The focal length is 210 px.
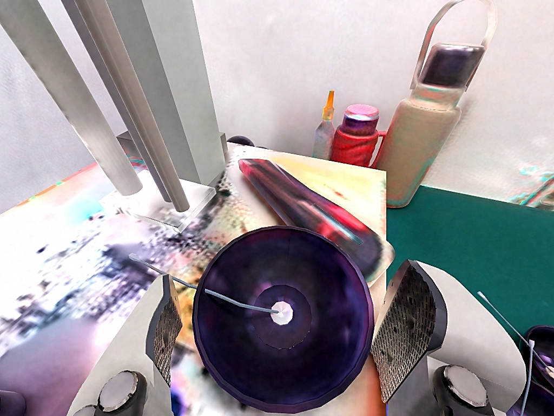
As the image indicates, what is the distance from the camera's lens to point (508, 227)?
375 mm

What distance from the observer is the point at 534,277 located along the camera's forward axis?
30.7 cm

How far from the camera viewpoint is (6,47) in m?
0.310

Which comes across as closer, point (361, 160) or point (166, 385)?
point (166, 385)

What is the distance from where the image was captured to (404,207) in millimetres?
411

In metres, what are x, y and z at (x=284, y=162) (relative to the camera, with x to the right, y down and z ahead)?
(0.008, -0.050, 0.231)

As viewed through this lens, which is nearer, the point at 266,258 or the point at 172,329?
the point at 172,329

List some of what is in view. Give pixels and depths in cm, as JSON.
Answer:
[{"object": "beige thermos", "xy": [412, 153], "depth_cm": 32.6}, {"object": "dark hollow half ball", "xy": [288, 277], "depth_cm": 12.7}]

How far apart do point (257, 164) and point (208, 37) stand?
420 millimetres

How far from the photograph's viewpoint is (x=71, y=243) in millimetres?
154

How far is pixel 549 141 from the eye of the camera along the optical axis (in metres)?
0.358

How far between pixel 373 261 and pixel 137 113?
156mm

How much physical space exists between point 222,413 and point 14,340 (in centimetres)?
11.7

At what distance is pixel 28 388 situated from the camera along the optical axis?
97 millimetres

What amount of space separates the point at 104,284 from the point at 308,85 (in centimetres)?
46.1

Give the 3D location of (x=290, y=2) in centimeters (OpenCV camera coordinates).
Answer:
(2.3, -35.2, 36.0)

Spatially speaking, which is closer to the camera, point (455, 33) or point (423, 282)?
point (423, 282)

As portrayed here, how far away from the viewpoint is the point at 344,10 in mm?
342
